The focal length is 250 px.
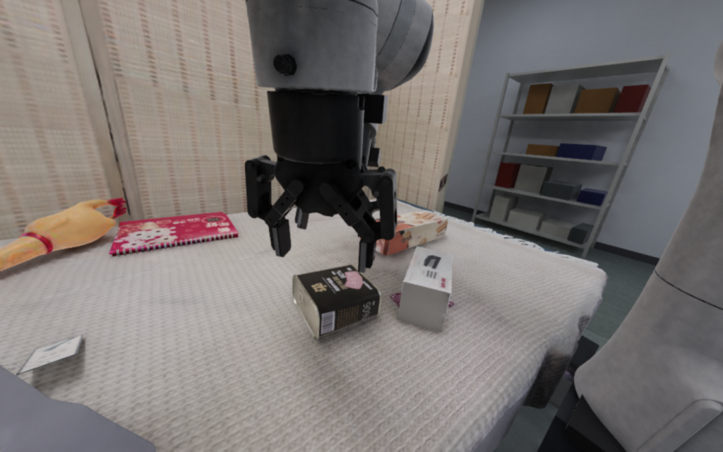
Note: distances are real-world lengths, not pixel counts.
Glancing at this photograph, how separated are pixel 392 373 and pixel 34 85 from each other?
0.866 m

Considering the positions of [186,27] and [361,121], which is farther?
[186,27]

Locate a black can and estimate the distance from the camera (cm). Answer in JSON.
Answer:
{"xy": [337, 292], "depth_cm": 32.0}

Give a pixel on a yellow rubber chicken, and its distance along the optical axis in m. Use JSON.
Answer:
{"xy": [76, 230], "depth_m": 0.439}

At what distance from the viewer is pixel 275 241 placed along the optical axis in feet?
0.851

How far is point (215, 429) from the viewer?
0.675ft

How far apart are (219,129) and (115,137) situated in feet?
0.799

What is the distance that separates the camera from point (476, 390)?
25.6cm

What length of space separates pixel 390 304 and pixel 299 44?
33.5 cm

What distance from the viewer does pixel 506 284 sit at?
461 mm

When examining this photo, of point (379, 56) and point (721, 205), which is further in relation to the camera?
point (379, 56)

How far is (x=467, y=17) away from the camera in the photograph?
0.801 m

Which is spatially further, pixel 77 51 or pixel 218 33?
pixel 218 33

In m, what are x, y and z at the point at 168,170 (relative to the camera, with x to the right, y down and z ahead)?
(-0.551, -0.158, 0.708)

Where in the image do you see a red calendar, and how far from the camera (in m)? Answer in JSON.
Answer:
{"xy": [175, 232], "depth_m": 0.536}

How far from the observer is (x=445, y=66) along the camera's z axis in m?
0.890

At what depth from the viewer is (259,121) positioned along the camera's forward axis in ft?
2.769

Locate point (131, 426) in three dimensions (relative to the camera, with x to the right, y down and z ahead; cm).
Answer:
(-18.9, 16.4, 20.3)

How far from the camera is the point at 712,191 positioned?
0.178 m

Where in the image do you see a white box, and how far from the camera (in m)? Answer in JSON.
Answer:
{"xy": [431, 275], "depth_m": 0.354}

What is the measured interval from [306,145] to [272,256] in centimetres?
36.4
